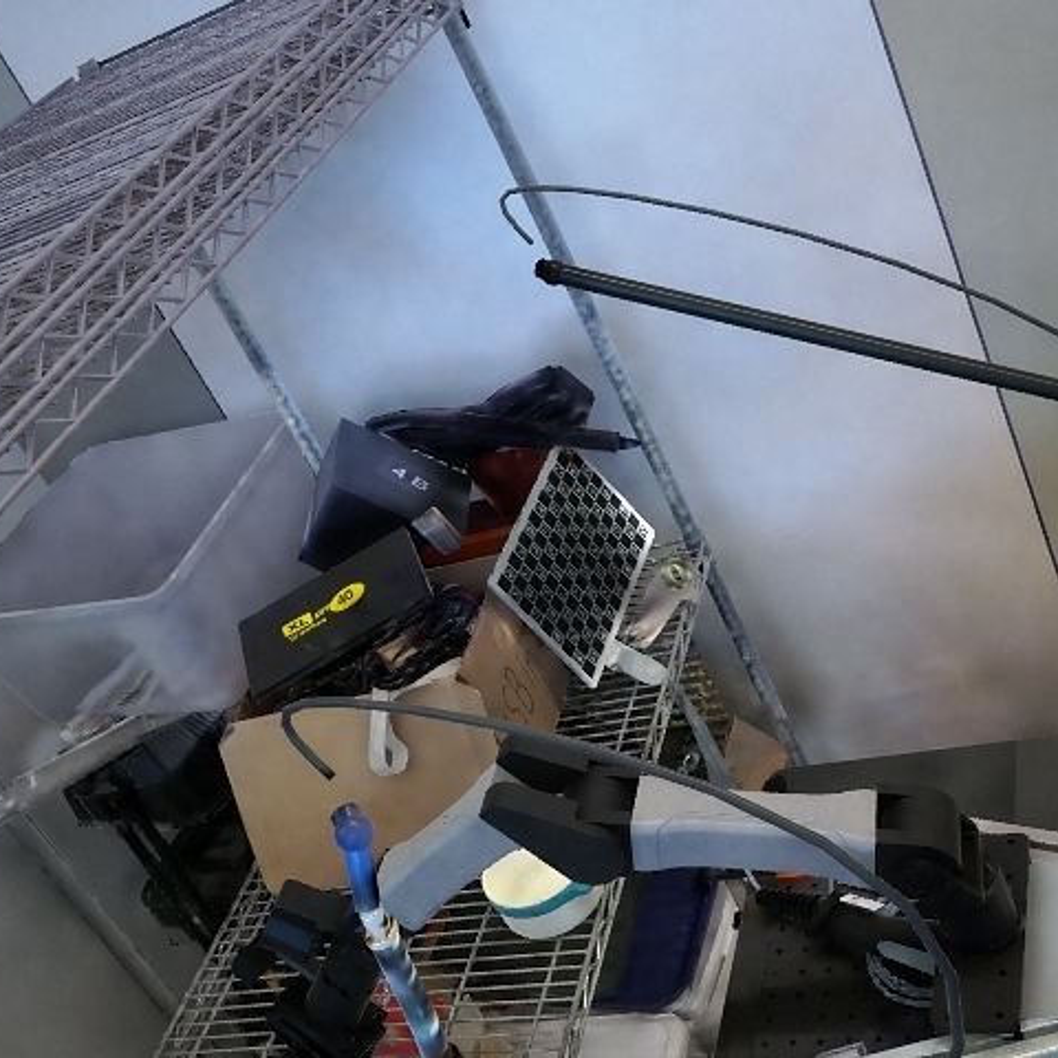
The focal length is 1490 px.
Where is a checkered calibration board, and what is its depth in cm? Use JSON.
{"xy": [571, 574], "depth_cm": 192.0}
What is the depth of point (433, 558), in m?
1.936
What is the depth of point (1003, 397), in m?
1.978
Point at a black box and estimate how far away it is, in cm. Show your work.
Pixel: (289, 631)
Endpoints: (244, 665), (420, 562)
Size in pixels = sqrt((420 - 244)^2 + (665 - 562)^2) = 204 px
Real size ≈ 25.4 cm
Depth = focal length * real size / size in pixels = 1490 * 25.4 / 204 = 185.5 cm
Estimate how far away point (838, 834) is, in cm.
117.8
